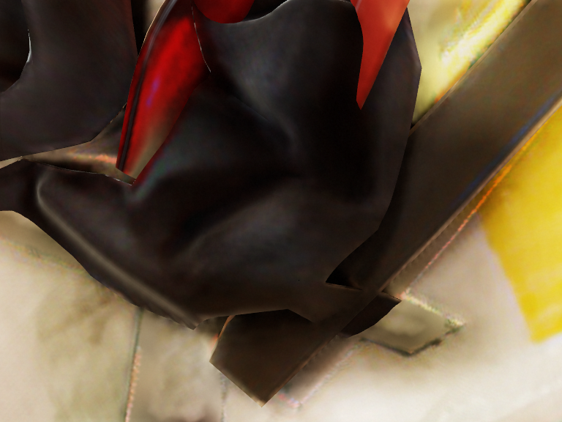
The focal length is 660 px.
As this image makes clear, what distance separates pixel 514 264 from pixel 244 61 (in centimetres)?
9.7

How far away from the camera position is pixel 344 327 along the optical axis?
18.3 cm

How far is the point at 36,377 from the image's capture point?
0.18 meters

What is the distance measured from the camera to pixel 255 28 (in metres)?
0.15

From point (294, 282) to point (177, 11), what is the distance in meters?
0.07

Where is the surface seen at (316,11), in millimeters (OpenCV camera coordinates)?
(8, -44, 146)

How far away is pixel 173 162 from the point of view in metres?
0.15

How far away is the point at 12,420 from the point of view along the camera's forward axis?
178 mm

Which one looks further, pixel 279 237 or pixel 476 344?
pixel 476 344

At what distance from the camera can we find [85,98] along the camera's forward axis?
0.16 m

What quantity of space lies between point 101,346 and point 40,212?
0.130ft

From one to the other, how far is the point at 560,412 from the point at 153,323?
0.12 metres

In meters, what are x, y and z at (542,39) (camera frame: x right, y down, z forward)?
(0.066, -0.043, 0.170)

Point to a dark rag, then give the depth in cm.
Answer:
(181, 243), 15.7 cm

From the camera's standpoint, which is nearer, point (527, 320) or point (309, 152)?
point (309, 152)

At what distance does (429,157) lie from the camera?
172 millimetres

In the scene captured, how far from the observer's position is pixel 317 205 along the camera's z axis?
0.512 feet
